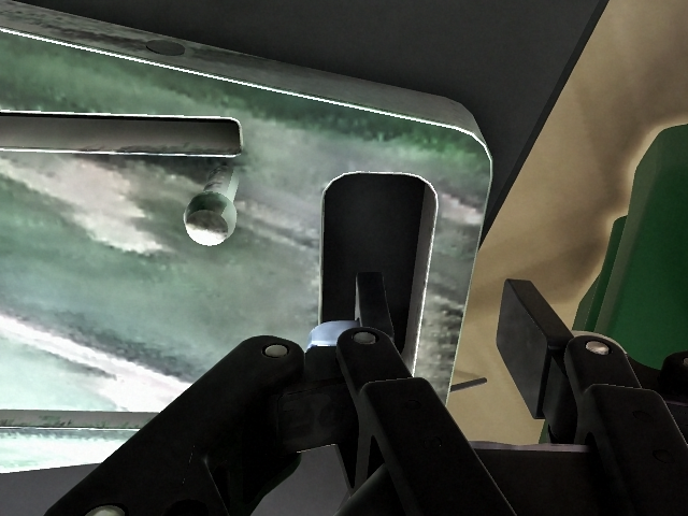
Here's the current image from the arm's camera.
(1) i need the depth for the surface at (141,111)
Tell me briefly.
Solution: I'd estimate 0.143 m.
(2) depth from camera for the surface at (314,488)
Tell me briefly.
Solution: It's about 0.266 m away.
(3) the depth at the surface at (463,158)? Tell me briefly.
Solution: It's roughly 0.151 m from the lens.
